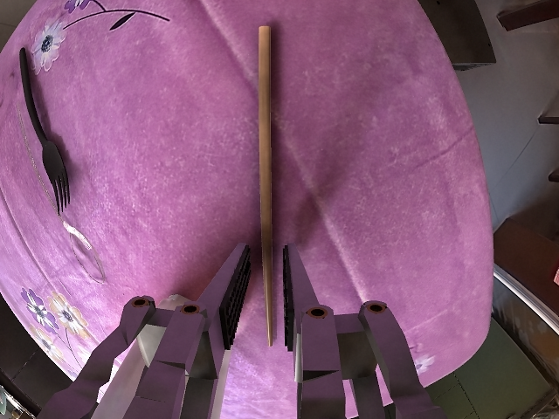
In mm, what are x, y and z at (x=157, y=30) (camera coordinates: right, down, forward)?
(-78, -114, 114)

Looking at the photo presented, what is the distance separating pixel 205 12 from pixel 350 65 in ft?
0.312

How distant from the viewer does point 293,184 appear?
0.145 metres

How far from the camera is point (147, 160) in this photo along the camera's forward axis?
0.457 ft

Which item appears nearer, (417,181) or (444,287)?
(417,181)

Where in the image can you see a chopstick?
(265, 172)

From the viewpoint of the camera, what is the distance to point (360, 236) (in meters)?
0.155

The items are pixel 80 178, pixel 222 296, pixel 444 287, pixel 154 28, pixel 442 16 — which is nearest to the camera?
pixel 222 296

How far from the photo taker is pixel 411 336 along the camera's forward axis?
188 millimetres

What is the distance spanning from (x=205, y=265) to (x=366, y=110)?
14.5 centimetres

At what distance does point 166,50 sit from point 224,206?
0.108 m

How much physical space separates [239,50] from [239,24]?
0.018 meters

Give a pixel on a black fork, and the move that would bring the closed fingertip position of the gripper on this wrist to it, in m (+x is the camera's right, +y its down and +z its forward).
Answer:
(51, 158), offset (-0.176, -0.073, -0.015)

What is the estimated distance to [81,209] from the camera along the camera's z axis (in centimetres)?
14.9

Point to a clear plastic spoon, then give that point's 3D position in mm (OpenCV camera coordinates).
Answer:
(86,249), at (-160, 33, 158)

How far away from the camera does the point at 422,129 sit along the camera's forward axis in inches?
5.28

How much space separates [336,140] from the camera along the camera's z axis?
137 mm

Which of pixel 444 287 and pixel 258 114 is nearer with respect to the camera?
pixel 258 114

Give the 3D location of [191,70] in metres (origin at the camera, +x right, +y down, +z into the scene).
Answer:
(-0.052, -0.083, 0.124)

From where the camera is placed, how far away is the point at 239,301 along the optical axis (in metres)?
0.104
